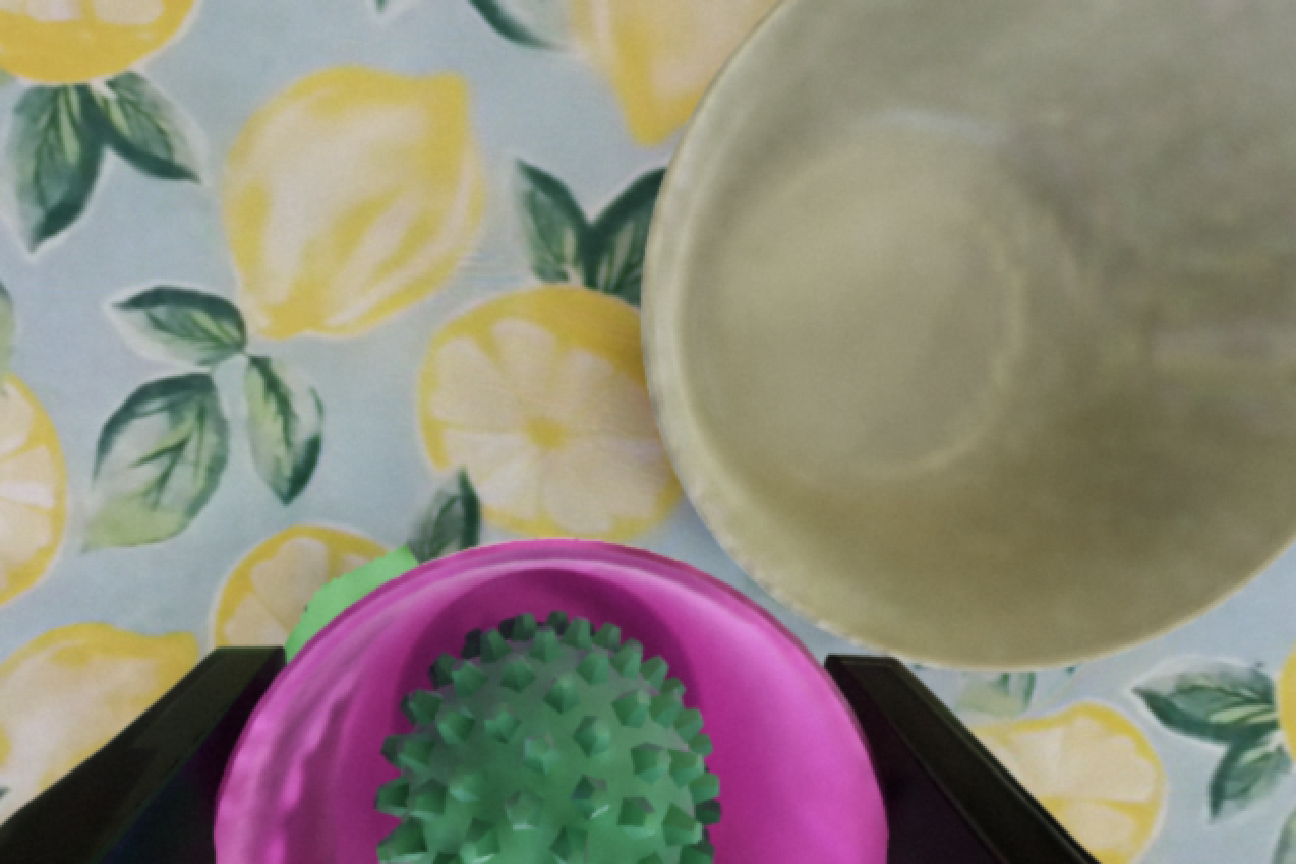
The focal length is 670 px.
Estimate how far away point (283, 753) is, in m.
0.06
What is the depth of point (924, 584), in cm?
15.5
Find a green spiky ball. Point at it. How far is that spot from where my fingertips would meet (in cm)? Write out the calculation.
Where the fingertips would meet: pixel (554, 718), depth: about 7.6 cm
Green spiky ball: pixel (586, 773), depth: about 6.0 cm
Forward = object depth - fingertip depth = 6.0 - 7.6 = -1.6 cm
Right of the fingertips: about 0.3 cm
Down from the fingertips: about -0.2 cm
Straight-line distance = sqrt(forward^2 + right^2 + down^2) = sqrt((-1.6)^2 + 0.3^2 + (-0.2)^2) = 1.6 cm
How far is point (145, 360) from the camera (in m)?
0.19
